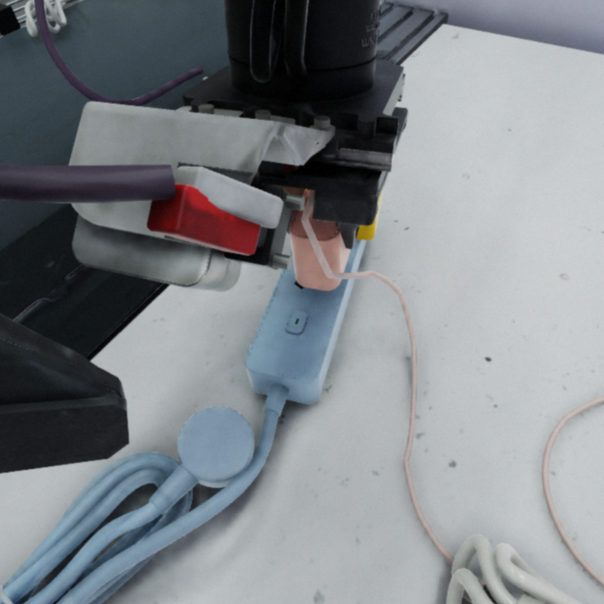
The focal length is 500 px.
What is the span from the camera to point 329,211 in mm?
176

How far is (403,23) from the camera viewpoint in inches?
24.65

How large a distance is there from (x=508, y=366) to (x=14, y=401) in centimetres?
28.0

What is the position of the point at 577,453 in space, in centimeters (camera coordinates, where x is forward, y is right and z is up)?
(26.5, 14.9, -8.2)

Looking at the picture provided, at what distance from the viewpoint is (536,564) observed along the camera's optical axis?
0.763 ft

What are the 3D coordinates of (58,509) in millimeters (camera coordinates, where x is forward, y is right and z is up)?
(264, -127, -108)

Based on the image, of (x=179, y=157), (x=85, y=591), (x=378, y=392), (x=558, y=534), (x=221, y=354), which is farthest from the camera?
(x=221, y=354)

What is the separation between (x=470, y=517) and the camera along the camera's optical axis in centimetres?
24.8

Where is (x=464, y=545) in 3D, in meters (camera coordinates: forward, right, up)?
(0.216, 0.071, -0.107)

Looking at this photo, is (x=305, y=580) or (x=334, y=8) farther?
(x=305, y=580)

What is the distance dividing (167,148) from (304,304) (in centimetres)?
18.5

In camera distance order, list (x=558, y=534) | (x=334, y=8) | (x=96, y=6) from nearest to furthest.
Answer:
(x=334, y=8), (x=558, y=534), (x=96, y=6)

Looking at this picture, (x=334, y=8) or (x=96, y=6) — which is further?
(x=96, y=6)

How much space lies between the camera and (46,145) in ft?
1.586

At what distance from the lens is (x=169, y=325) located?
0.338m

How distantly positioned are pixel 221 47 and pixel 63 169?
0.583m

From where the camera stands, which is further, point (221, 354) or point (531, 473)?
point (221, 354)

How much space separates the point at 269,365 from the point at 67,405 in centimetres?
19.6

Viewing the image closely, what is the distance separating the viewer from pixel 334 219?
17.7 centimetres

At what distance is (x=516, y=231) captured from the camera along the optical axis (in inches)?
14.79

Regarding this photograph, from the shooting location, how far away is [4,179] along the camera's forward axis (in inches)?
3.64

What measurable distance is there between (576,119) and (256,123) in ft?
1.512

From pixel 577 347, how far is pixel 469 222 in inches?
5.00
